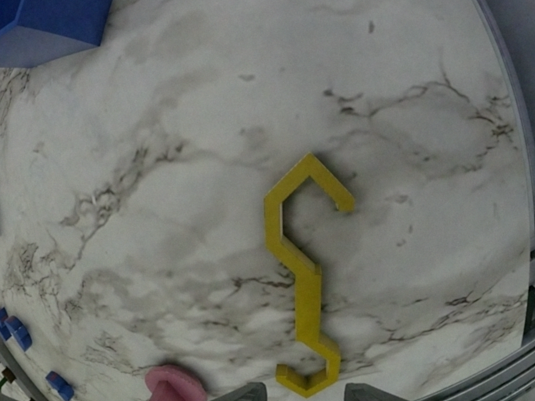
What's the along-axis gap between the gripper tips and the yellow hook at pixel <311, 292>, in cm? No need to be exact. Still 4 centimetres.
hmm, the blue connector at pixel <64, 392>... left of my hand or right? The blue connector at pixel <64, 392>? left.
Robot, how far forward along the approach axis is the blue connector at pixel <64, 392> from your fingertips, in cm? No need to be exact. Around 3 centimetres forward.
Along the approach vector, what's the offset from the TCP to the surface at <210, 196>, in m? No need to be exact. The surface at <210, 196> is 0.05 metres ahead.
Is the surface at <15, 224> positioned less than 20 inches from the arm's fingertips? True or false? true
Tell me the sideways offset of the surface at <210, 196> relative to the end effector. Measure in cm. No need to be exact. Just about 4 centimetres left.
